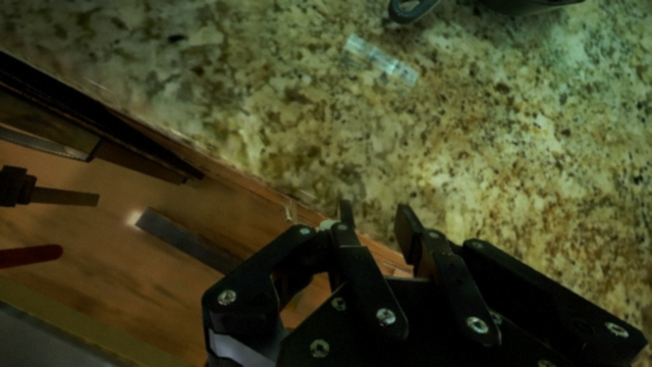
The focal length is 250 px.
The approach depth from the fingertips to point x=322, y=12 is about 0.097 metres.
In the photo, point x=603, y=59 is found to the right of the gripper.
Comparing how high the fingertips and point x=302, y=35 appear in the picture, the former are lower.
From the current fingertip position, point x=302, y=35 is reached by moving 0.053 metres left, 0.124 metres up and 0.083 metres forward.
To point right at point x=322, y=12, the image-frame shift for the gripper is up.
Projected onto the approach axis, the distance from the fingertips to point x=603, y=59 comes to 0.157 metres.
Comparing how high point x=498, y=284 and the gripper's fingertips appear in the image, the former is lower.
